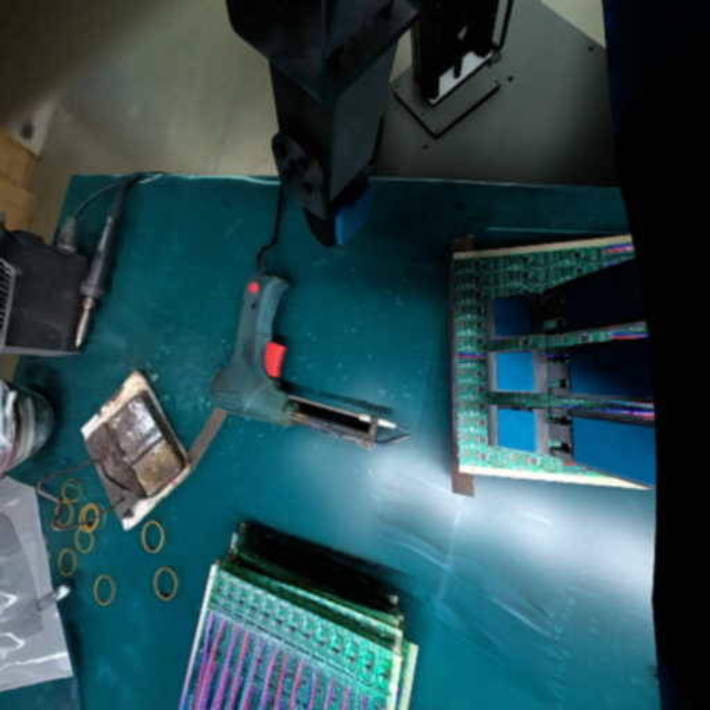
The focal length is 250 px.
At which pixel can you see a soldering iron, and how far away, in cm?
(103, 250), 34.8 cm

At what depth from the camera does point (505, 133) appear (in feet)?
1.818

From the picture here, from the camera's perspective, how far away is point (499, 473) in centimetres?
18.0

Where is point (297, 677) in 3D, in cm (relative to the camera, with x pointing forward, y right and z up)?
(18.7, -4.2, -23.7)

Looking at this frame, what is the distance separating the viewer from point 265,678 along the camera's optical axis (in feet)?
0.624

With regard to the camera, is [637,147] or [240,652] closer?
[637,147]

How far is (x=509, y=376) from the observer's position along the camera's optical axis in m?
0.147

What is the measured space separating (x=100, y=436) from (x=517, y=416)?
18.02 inches

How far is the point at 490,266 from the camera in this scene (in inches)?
7.58

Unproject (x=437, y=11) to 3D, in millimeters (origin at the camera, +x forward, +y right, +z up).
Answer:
(420, 136, 567)

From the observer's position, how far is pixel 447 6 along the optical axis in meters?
0.451

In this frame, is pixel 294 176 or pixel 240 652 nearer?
pixel 294 176

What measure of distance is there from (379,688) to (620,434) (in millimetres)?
226

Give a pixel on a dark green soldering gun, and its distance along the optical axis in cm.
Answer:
(241,376), 24.5 cm

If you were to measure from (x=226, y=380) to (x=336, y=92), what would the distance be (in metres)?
0.240

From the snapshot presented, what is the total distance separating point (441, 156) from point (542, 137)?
201 mm

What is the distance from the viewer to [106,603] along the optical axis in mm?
306

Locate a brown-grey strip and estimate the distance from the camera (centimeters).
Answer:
(214, 420), 28.7 centimeters

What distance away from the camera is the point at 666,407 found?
0.49 inches

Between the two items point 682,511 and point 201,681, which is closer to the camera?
point 682,511
